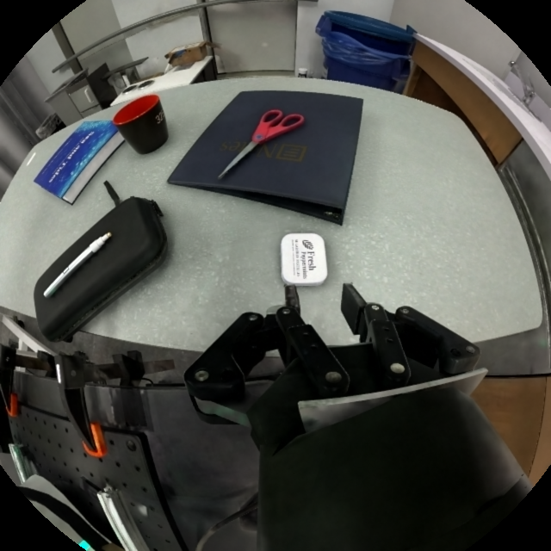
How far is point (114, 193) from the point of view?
0.983 ft

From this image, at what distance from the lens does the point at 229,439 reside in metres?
0.158

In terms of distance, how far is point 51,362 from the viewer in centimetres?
22.6

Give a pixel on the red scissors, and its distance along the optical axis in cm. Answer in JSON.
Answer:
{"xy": [263, 129], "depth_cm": 29.8}

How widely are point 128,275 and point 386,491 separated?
0.871ft

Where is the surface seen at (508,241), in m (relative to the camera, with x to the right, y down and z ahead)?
(0.443, -0.065, 0.274)

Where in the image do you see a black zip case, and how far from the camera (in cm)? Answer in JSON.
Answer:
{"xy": [60, 318], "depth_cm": 18.7}

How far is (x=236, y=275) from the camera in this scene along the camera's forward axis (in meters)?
0.256

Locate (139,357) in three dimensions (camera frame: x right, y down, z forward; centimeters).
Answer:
(-18.4, 11.1, 25.9)

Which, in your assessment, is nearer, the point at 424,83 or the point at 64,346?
the point at 424,83

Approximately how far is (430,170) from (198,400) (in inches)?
17.93

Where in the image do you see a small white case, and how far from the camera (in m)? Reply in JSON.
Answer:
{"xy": [300, 259], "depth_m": 0.246}

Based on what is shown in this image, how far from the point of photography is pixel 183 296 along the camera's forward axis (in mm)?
249

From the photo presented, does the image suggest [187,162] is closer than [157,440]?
No

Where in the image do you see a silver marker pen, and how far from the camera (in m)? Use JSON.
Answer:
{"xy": [93, 246], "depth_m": 0.201}

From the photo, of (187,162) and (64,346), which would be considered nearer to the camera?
(187,162)

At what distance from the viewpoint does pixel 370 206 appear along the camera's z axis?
0.287 metres

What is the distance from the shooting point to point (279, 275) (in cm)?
25.6

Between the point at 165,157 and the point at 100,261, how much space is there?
8.62 inches

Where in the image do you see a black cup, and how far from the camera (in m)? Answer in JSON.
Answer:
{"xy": [136, 126], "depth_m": 0.264}

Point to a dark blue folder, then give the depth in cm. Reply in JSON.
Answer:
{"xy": [322, 171], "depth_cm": 26.4}

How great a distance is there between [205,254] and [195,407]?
8.09 inches

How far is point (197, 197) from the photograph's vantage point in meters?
0.293
